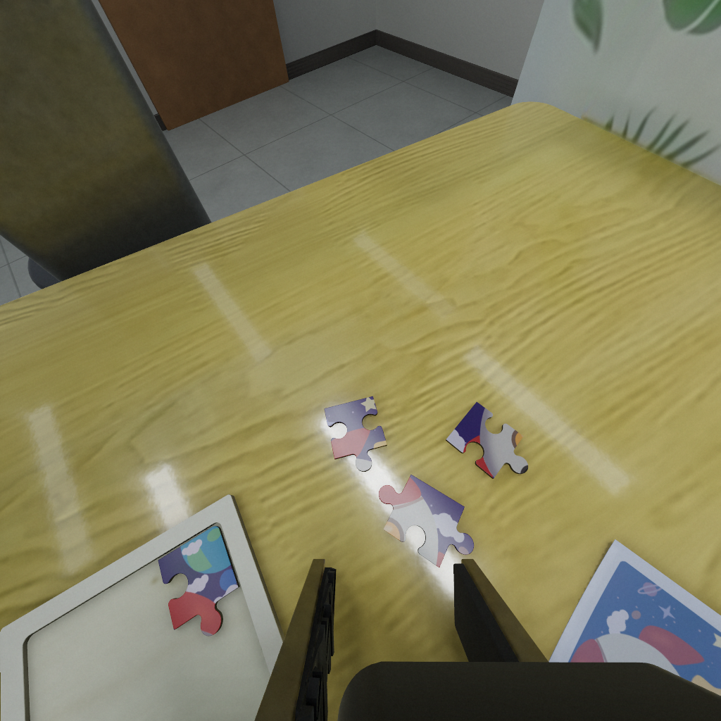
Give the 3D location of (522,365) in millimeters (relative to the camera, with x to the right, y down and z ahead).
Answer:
(102, 3, 195)

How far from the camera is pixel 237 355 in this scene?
208 mm

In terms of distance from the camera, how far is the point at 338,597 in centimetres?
14.3

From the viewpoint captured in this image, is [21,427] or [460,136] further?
[460,136]

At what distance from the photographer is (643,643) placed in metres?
0.130

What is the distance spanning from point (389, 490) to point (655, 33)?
41.4 centimetres

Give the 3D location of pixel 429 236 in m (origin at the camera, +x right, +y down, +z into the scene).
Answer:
(0.057, -0.102, 0.254)

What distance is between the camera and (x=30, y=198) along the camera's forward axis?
23.2 cm

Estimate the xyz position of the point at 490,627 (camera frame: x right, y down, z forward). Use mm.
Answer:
(30, 62, 72)

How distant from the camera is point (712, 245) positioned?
23.5 centimetres

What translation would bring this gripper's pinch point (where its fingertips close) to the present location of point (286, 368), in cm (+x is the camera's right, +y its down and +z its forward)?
(-5.9, -6.8, 10.4)

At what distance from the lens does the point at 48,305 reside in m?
0.239

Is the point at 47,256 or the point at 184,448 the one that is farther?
the point at 47,256

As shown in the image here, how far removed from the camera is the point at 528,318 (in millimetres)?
211

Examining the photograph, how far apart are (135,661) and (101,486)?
8.5 cm

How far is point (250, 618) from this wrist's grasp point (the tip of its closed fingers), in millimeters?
84

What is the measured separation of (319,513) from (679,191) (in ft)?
1.265

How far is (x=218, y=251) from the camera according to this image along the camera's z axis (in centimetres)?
25.8

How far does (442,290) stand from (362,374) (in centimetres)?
8.9

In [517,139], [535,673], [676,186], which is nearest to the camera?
[535,673]

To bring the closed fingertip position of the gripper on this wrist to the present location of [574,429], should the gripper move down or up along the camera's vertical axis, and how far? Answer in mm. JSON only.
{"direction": "up", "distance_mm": 35}

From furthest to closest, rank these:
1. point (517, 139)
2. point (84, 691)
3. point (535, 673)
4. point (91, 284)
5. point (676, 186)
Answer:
1. point (517, 139)
2. point (676, 186)
3. point (91, 284)
4. point (84, 691)
5. point (535, 673)

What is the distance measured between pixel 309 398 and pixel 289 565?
86mm

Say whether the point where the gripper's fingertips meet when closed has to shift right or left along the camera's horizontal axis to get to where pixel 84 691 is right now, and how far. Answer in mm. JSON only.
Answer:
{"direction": "left", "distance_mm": 126}

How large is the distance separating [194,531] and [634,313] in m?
0.298

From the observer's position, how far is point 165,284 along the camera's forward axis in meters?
0.243
